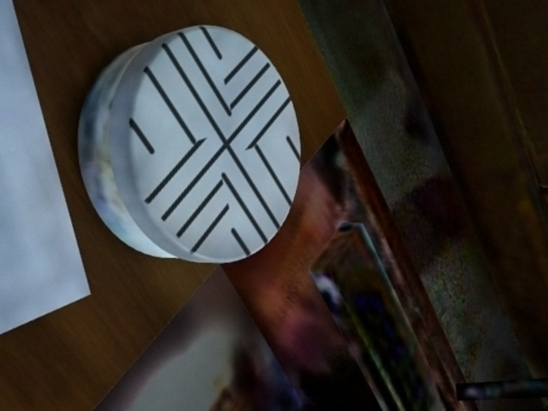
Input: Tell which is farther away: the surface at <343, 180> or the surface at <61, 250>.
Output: The surface at <343, 180> is further away.
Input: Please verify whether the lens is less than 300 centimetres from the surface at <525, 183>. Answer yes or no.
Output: Yes.
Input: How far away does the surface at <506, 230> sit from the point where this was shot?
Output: Somewhere near 110.3 centimetres.
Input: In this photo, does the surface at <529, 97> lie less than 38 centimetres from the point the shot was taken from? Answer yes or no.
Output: No.
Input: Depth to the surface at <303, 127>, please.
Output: It's about 43.1 centimetres away.
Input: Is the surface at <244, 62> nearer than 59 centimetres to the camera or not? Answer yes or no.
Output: Yes.
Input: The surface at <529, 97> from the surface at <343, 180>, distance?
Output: Around 55.3 centimetres.
